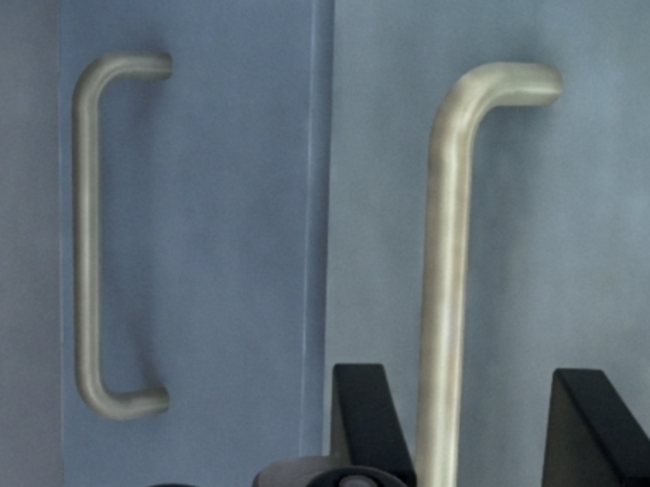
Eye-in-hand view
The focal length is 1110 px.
Operator: From where this photo was taken, how far away is point (515, 403)?
Robot: 23.1 centimetres
Operator: Which is further off, point (626, 415) or point (249, 319)?
Robot: point (249, 319)
Operator: How far away from the viewer does point (10, 120) sit?
Robot: 41.8 centimetres
